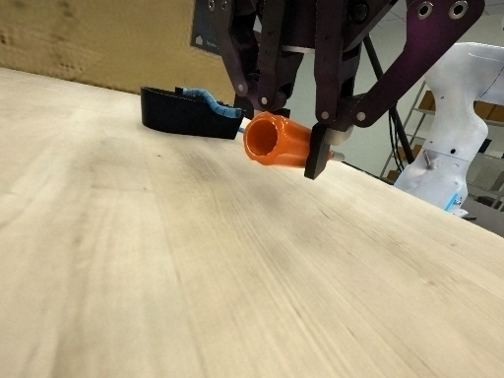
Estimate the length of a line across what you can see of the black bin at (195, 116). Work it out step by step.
Actual span ≈ 17.3 cm
Edges: (140, 106), (242, 118)
Apparent span = √((242 - 140)² + (118 - 106)²) = 103 px
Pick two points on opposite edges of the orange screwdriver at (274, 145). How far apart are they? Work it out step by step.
Actual span ≈ 2.6 cm
Edges: (269, 166), (283, 117)
Apparent span = √((283 - 269)² + (166 - 117)²) = 51 px
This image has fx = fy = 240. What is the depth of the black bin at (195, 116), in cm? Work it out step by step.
Distance from the camera = focal length × actual span / apparent span = 240 × 17.3 / 103 = 40.3 cm
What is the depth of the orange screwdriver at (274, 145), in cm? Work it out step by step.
Distance from the camera = focal length × actual span / apparent span = 240 × 2.6 / 51 = 12.2 cm
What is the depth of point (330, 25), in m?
0.106
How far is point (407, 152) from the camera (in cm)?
106.0
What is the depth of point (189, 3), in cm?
72.8
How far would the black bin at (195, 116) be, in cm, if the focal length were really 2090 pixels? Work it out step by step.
Distance from the camera = focal length × actual span / apparent span = 2090 × 17.3 / 103 = 351.0 cm
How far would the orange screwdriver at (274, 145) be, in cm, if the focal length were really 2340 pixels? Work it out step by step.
Distance from the camera = focal length × actual span / apparent span = 2340 × 2.6 / 51 = 119.3 cm
